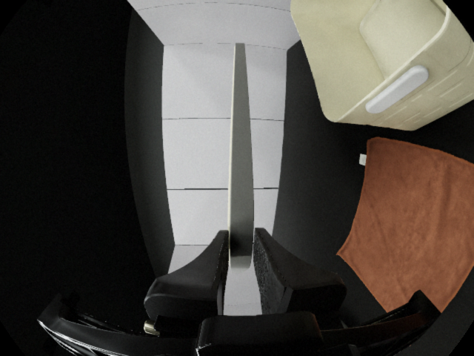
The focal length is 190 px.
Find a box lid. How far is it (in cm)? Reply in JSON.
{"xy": [244, 220], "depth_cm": 11.6}
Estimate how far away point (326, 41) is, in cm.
28.9
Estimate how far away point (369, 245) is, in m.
0.36
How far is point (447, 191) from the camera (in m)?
0.17
